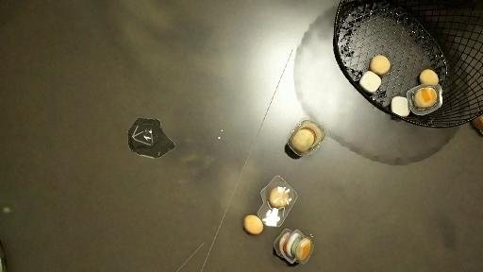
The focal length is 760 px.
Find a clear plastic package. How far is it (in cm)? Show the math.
Location: (278, 204)
Edge pixels: (263, 221), (286, 182)
Apparent span = √((286 - 263)² + (221 - 182)²) = 45 px
Actual span ≈ 5.2 cm
Distance = focal length × actual span / apparent span = 760 × 5.2 / 45 = 87.8 cm
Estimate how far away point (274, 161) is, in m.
0.863
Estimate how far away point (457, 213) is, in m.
0.880
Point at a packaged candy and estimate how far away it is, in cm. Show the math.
Location: (420, 105)
Edge pixels: (409, 103), (441, 93)
Apparent span = √((441 - 409)² + (103 - 93)²) = 34 px
Actual span ≈ 3.9 cm
Distance = focal length × actual span / apparent span = 760 × 3.9 / 34 = 87.2 cm
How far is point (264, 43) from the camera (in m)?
0.878
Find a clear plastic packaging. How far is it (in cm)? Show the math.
Location: (142, 135)
Edge pixels: (135, 120), (159, 157)
Apparent span = √((159 - 135)² + (157 - 120)²) = 44 px
Actual span ≈ 4.9 cm
Distance = focal length × actual span / apparent span = 760 × 4.9 / 44 = 84.6 cm
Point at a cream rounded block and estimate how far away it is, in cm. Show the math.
Location: (372, 85)
Edge pixels: (362, 76), (378, 88)
Apparent span = √((378 - 362)² + (88 - 76)²) = 20 px
Actual span ≈ 2.3 cm
Distance = focal length × actual span / apparent span = 760 × 2.3 / 20 = 87.4 cm
